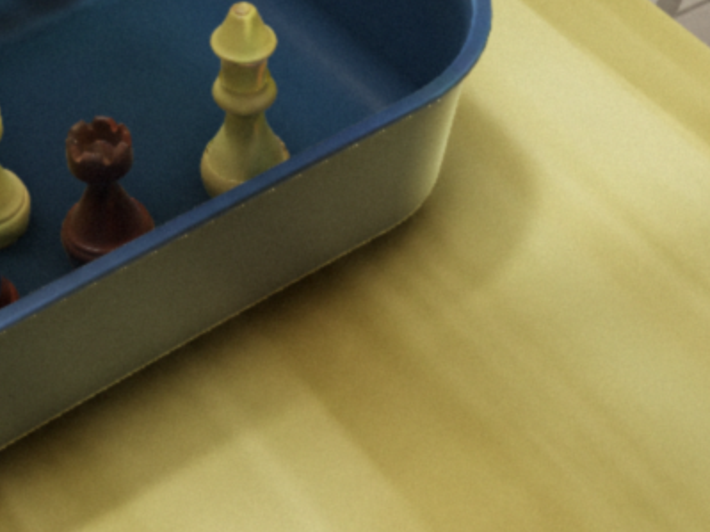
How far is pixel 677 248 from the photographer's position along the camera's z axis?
46.4 cm

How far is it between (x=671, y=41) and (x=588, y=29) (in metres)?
0.03

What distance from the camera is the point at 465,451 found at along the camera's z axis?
1.358 feet

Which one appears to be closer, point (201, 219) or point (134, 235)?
point (201, 219)

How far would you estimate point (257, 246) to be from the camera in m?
0.42

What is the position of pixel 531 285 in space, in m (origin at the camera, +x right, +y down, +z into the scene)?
(0.049, 0.005, 0.453)

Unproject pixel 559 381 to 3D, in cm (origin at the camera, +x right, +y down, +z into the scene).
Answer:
(5.4, 3.0, 43.0)

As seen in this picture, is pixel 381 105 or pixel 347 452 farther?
pixel 381 105

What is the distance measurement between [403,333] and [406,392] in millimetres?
20

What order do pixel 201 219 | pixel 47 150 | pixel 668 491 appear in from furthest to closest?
pixel 47 150
pixel 668 491
pixel 201 219

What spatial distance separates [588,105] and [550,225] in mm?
54

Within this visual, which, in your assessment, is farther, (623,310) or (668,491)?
(623,310)

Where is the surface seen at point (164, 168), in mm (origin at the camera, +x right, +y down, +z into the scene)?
(-55, -28, 475)

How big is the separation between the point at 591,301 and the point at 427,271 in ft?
0.15

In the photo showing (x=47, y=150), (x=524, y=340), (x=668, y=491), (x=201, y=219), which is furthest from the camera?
(x=47, y=150)

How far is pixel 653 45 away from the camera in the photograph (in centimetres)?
52.5

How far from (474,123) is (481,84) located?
0.02 metres

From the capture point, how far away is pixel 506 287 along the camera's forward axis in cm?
45.2

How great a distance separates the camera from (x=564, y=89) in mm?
509

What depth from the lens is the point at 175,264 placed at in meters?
0.40

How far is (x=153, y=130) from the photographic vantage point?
48.5cm

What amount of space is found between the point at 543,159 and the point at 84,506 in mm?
175

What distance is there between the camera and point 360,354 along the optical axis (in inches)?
17.09
